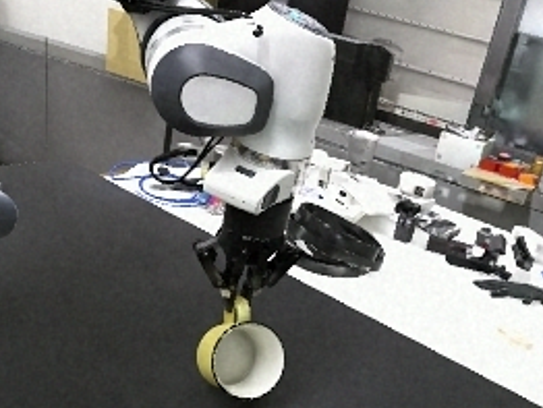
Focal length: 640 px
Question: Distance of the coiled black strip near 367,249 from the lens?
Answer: Roughly 130.5 cm

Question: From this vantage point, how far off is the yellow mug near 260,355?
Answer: Roughly 83.6 cm

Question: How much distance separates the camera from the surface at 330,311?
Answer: Roughly 109.0 cm

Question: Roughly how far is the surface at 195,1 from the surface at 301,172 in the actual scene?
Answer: Roughly 20.4 cm

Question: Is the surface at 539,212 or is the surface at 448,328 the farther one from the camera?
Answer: The surface at 539,212

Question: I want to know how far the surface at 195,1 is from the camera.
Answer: Roughly 70.6 cm

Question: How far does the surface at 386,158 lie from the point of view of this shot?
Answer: Roughly 226.2 cm

